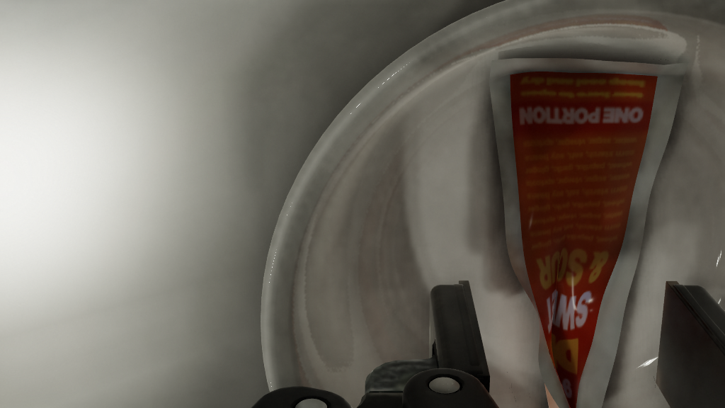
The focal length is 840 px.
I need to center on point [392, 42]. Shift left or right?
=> left
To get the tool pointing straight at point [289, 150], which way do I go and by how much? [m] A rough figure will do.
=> 0.06m left, then 0.03m up
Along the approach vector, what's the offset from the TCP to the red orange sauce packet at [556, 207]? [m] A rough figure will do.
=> roughly 0.02m
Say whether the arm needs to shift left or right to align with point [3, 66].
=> left
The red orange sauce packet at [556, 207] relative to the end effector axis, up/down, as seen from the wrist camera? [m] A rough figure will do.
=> 0.02m up
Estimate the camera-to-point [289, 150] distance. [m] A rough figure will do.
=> roughly 0.19m
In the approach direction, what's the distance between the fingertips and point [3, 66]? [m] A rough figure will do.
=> roughly 0.03m
